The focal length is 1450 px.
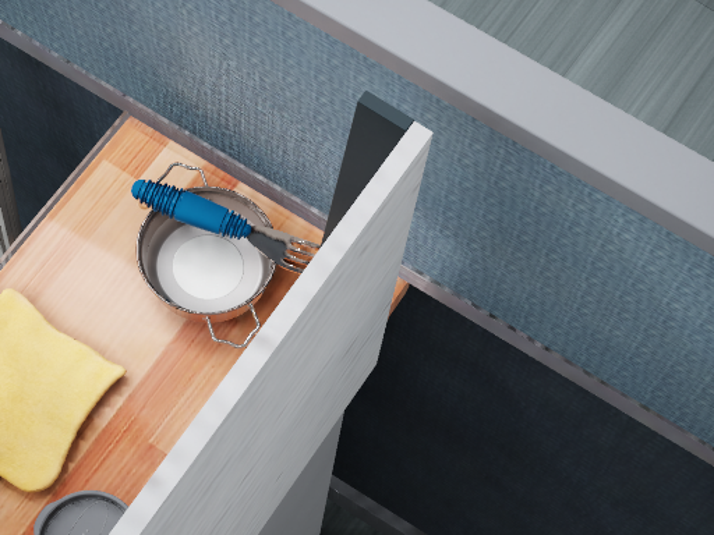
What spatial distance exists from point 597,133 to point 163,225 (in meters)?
0.39

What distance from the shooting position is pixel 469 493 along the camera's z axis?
1.48 metres

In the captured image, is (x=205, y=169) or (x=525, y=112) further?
(x=205, y=169)

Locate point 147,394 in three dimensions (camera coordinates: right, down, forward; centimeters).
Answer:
(-15.0, 9.1, 103.6)

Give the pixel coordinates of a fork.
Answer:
(201, 218)

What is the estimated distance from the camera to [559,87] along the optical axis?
0.81m

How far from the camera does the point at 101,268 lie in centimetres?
107.1

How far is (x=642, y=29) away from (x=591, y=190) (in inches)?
51.37

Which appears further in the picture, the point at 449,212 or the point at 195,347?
the point at 195,347

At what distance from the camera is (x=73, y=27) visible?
105.1cm

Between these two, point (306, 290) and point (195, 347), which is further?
point (195, 347)

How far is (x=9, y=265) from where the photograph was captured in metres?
1.07

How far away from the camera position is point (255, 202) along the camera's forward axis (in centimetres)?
110.0

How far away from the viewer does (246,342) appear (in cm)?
102.6

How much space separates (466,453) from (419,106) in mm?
589

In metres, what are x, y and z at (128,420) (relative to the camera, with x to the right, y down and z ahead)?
(-0.162, 0.109, 1.028)

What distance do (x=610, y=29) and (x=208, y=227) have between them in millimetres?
1170

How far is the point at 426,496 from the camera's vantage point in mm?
1578
